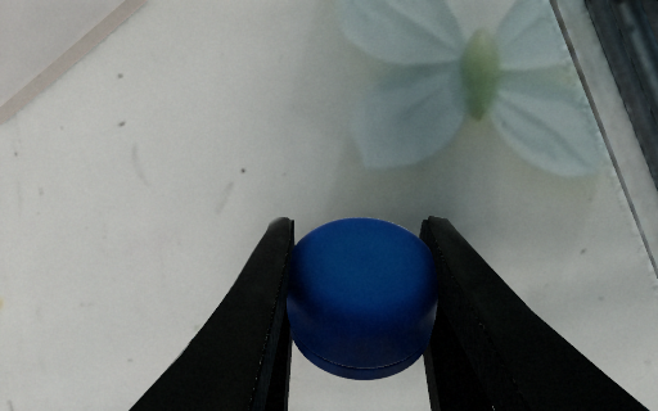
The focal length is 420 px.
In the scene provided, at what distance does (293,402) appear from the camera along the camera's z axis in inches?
5.49

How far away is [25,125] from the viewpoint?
0.150 metres

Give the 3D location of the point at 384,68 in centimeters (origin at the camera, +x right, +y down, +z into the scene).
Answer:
(2.0, -4.8, 14.6)

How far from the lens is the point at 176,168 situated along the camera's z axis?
147 mm

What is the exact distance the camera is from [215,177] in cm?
14.6

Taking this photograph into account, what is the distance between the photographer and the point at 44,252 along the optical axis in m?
0.147

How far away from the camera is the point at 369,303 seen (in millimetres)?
70

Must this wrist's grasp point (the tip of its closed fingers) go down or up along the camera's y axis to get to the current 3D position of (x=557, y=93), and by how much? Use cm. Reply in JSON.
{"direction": "up", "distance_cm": 4.5}

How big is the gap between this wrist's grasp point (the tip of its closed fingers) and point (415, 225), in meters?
0.055

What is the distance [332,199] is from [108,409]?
104mm

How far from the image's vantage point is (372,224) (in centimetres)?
8.7

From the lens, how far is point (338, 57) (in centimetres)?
14.7

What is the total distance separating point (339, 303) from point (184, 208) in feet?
0.305

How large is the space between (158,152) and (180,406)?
119 mm

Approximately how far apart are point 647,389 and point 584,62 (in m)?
0.114

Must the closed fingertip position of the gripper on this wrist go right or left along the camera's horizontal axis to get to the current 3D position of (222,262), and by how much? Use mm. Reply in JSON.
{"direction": "left", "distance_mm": 43}

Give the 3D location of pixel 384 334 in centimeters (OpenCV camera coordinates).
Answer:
(0.9, 2.1, 6.9)

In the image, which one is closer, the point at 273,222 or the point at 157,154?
the point at 273,222

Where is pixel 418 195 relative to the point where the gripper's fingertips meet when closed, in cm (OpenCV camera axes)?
(2.4, -1.0, 5.0)

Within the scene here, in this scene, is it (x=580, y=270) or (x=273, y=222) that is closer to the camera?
(x=273, y=222)

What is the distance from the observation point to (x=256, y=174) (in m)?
0.145

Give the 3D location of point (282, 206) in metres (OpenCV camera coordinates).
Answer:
(-0.016, 0.000, 0.144)

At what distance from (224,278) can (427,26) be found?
112 millimetres

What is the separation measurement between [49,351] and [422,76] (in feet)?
0.525

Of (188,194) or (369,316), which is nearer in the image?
(369,316)
